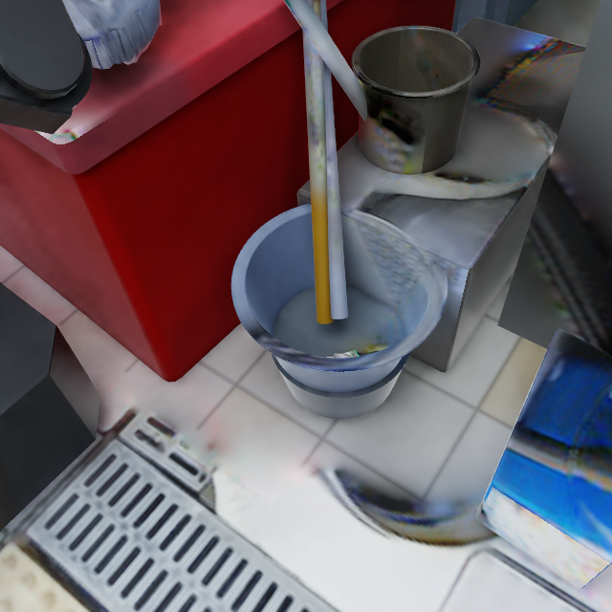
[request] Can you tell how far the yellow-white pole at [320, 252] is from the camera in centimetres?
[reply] 99.3
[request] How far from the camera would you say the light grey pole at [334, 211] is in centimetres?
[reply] 98.0
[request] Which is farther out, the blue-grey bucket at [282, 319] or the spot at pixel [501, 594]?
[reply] blue-grey bucket at [282, 319]
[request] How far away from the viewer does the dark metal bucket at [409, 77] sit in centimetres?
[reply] 109.3
